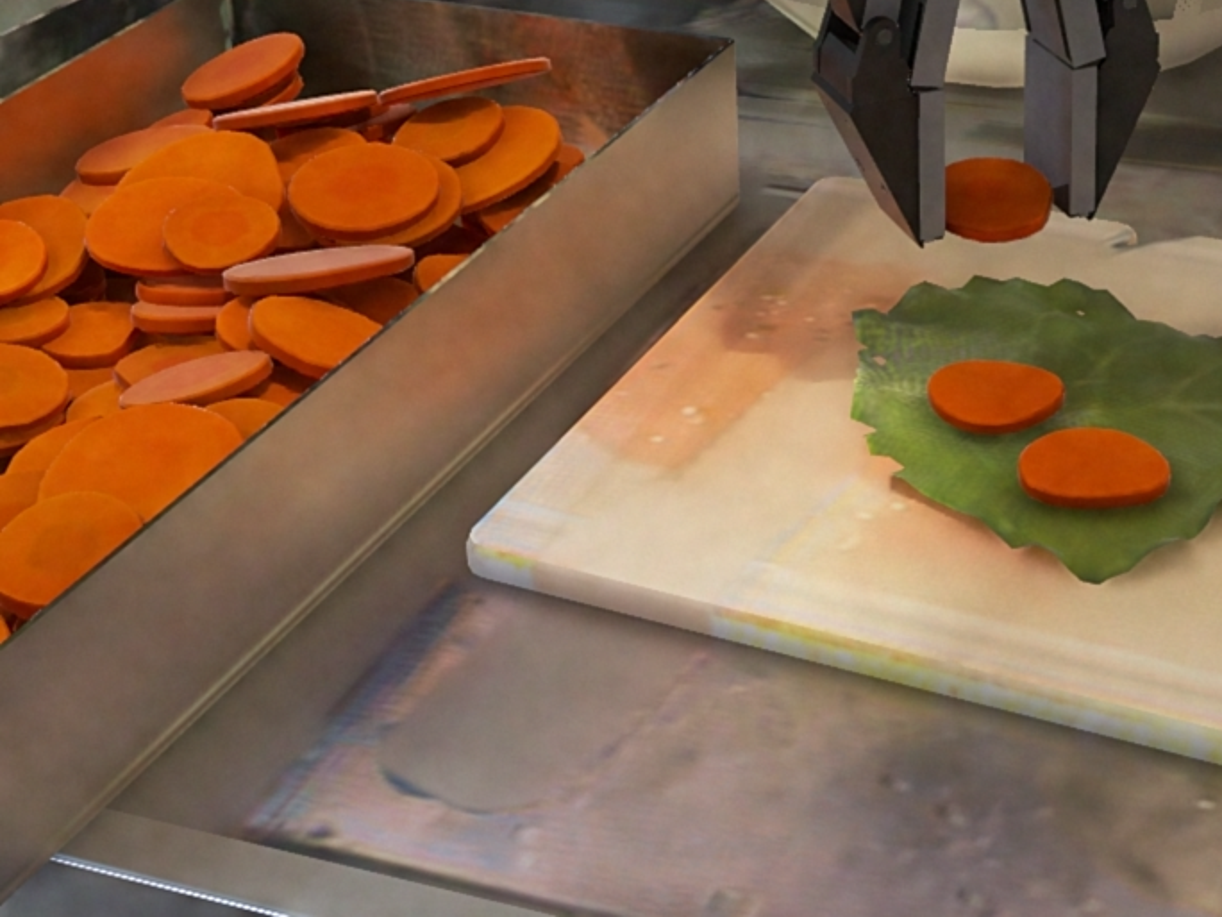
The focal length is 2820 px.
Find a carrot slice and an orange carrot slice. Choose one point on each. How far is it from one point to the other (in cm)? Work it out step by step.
Carrot slice: at (988, 211), depth ≈ 65.8 cm
Orange carrot slice: at (368, 179), depth ≈ 71.6 cm
Difference in the image plane ≈ 15.1 cm
Depth difference = 71.6 - 65.8 = 5.8 cm
Total distance = √(difference in the image plane² + depth difference²) = √(15.1² + 5.8²) = 16.2 cm
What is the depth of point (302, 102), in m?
0.765
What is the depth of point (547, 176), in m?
0.737
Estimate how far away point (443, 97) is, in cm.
81.2
